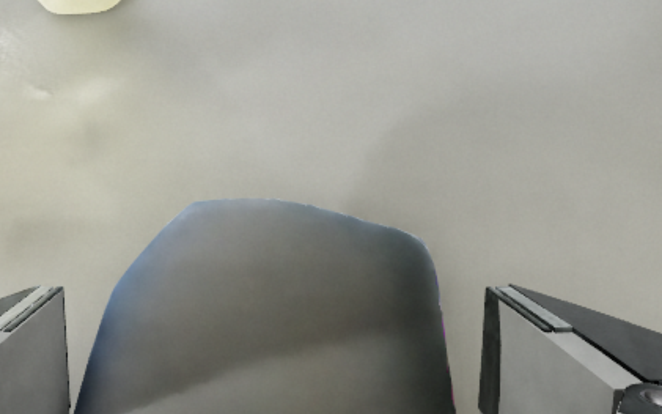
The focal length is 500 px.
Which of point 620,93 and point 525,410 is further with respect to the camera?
point 620,93

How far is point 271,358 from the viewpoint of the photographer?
10.4 centimetres

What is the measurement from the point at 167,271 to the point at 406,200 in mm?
100

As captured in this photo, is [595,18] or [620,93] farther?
[595,18]

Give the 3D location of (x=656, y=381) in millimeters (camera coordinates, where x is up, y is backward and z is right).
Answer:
(-22, -71, 41)

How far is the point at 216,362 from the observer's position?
0.333ft

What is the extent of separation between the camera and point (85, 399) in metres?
0.095

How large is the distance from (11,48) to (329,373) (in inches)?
7.75

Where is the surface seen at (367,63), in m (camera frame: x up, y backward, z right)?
(0.062, -0.215, 0.015)

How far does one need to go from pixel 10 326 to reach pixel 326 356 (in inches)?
2.37

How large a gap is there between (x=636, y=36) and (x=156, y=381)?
247 millimetres

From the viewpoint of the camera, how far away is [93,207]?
168 mm

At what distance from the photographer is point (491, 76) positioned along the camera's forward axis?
218mm

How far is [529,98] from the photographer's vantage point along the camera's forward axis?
214 millimetres

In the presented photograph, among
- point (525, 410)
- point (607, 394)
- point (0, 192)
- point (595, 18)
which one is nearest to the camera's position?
point (607, 394)

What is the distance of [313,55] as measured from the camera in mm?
214

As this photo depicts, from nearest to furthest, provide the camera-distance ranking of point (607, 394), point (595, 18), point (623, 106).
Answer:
point (607, 394) < point (623, 106) < point (595, 18)

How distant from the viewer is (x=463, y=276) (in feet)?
0.568

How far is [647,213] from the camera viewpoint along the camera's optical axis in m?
0.193

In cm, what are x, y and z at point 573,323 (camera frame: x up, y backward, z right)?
(-1.9, -8.8, 3.9)

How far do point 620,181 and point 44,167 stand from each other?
214mm

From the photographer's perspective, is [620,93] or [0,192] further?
[620,93]

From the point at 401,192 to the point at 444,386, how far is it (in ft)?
0.291
